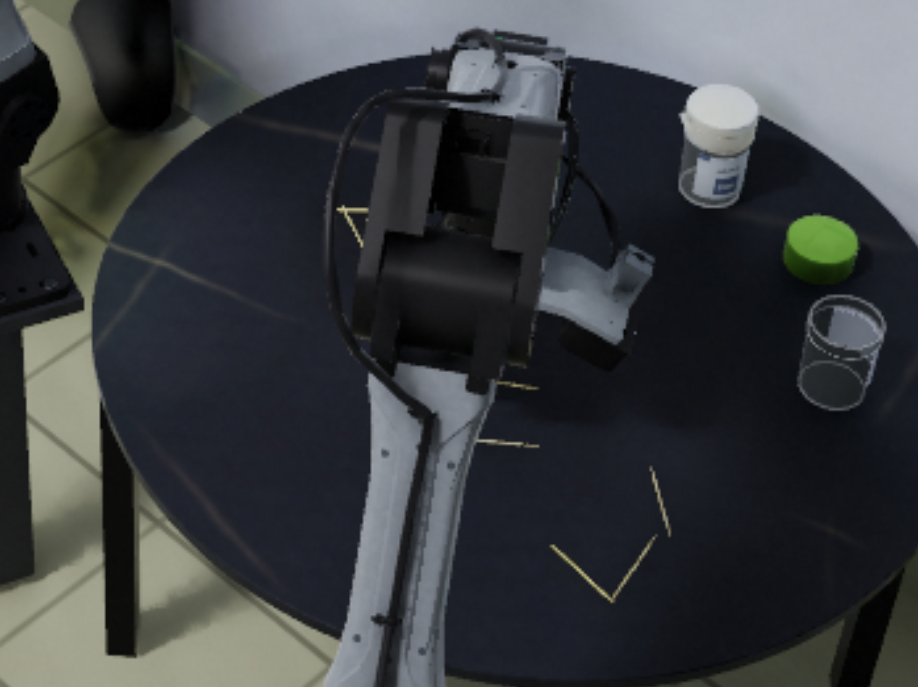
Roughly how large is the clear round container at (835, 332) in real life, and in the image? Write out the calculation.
True size ≈ 7.7 cm
Edge pixels: (821, 407), (855, 297)
Apparent size = √((855 − 821)² + (407 − 297)²) = 115 px
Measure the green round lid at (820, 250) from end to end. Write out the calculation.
True size ≈ 5.0 cm
Edge pixels: (784, 250), (857, 250)
Apparent size = 857 − 784 = 73 px
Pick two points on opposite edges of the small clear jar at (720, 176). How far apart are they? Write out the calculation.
True size ≈ 4.5 cm
Edge pixels: (681, 170), (744, 180)
Apparent size = √((744 − 681)² + (180 − 170)²) = 64 px
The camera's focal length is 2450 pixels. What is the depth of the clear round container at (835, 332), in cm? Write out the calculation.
Distance = focal length × true size ÷ apparent size = 2450 × 7.7 ÷ 115 = 164.0 cm
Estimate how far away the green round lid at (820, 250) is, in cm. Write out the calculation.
Distance = focal length × true size ÷ apparent size = 2450 × 5.0 ÷ 73 = 167.8 cm
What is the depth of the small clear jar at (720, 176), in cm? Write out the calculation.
Distance = focal length × true size ÷ apparent size = 2450 × 4.5 ÷ 64 = 172.3 cm
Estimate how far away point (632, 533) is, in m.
1.56
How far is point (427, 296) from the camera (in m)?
1.22
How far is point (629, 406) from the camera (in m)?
1.64
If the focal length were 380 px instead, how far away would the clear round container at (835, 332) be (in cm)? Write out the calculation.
Distance = focal length × true size ÷ apparent size = 380 × 7.7 ÷ 115 = 25.4 cm
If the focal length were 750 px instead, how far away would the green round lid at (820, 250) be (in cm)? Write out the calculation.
Distance = focal length × true size ÷ apparent size = 750 × 5.0 ÷ 73 = 51.4 cm
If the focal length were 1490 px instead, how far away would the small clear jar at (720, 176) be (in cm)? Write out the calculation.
Distance = focal length × true size ÷ apparent size = 1490 × 4.5 ÷ 64 = 104.8 cm
